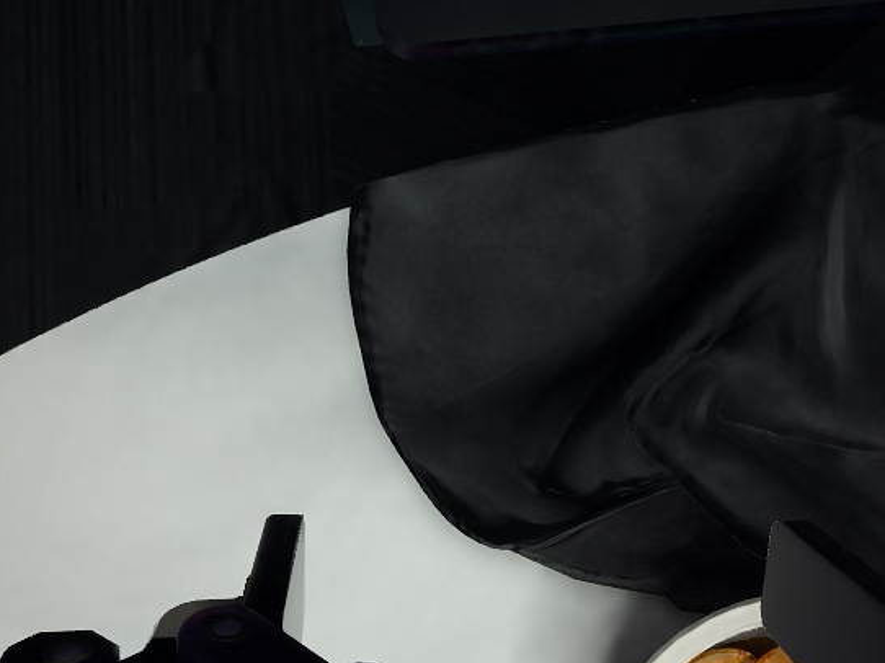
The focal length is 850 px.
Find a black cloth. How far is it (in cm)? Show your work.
Pixel: (647, 386)
Edge pixels: (669, 106), (697, 613)
Size in the image = √((697 - 669)² + (613 - 106)²) = 508 px
True size ≈ 22.2 cm
Distance from the camera = focal length · true size / size in the image = 850 · 22.2 / 508 = 37.1 cm
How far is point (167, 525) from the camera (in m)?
0.388
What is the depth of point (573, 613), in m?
0.370
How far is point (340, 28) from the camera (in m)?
1.168
